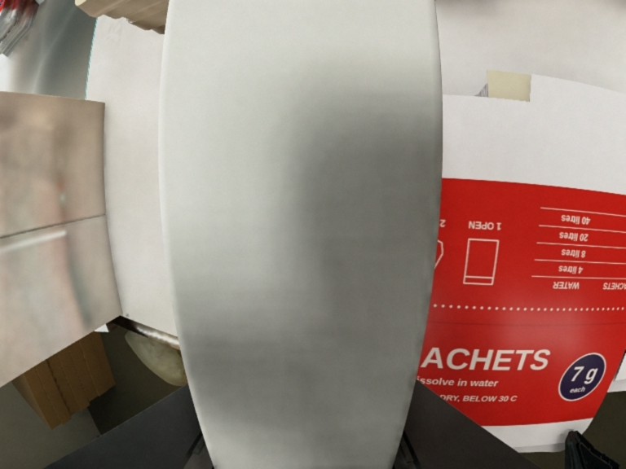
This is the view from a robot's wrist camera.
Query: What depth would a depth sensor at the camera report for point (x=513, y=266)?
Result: approximately 15.1 centimetres
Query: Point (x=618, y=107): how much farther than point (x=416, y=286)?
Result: approximately 7.9 centimetres
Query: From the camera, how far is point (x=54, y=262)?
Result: approximately 27.1 centimetres
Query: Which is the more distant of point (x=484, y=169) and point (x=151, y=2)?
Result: point (x=151, y=2)
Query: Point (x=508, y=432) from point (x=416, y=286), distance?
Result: approximately 24.4 centimetres
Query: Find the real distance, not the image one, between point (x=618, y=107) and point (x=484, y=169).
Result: approximately 10.8 centimetres
